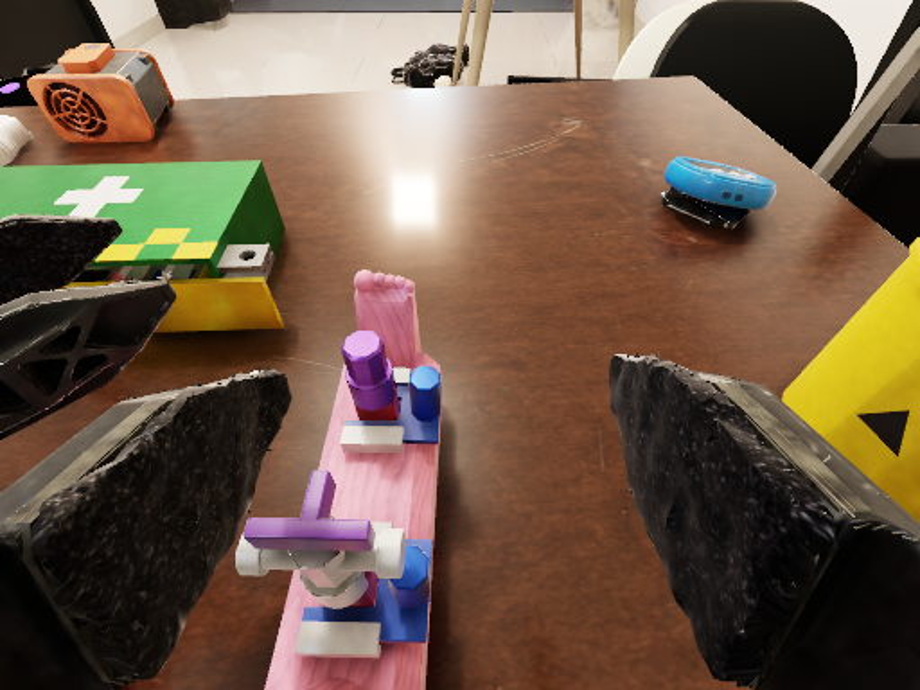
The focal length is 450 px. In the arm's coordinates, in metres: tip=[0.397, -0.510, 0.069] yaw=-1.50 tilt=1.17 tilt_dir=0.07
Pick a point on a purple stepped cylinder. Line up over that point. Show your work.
Purple stepped cylinder: at (374, 369)
Where the gripper would land: (454, 560)
Gap right in the image ≈ -0.027 m
Gap up in the image ≈ 0.043 m
Image right, in the arm's axes = (cos(yaw), sin(yaw)) = (cos(-1.50), sin(-1.50)) = (0.071, -0.997)
Image up, in the arm's axes = (-sin(yaw), cos(yaw)) = (0.997, 0.071)
Move = gap right · image right + gap up · image up = -0.027 · (0.071, -0.997) + 0.043 · (0.997, 0.071) = (0.041, 0.030) m
New position = tip + move = (0.397, -0.510) + (0.041, 0.030) = (0.438, -0.480) m
Distance to move = √(0.041² + 0.030²) = 0.051 m
Lined up to begin with (within 0.02 m)? 0.051 ≥ 0.02, so no
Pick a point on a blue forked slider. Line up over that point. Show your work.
Blue forked slider: at (396, 604)
Where the gripper would land: (454, 560)
Gap right in the image ≈ -0.018 m
Gap up in the image ≈ -0.026 m
Image right, in the arm's axes = (cos(yaw), sin(yaw)) = (cos(-1.50), sin(-1.50)) = (0.071, -0.997)
Image up, in the arm's axes = (-sin(yaw), cos(yaw)) = (0.997, 0.071)
Move = gap right · image right + gap up · image up = -0.018 · (0.071, -0.997) + (-0.026) · (0.997, 0.071) = (-0.027, 0.016) m
New position = tip + move = (0.397, -0.510) + (-0.027, 0.016) = (0.370, -0.494) m
Distance to move = √((-0.027)² + 0.016²) = 0.031 m
Lined up to begin with (within 0.02 m)? 0.031 ≥ 0.02, so no
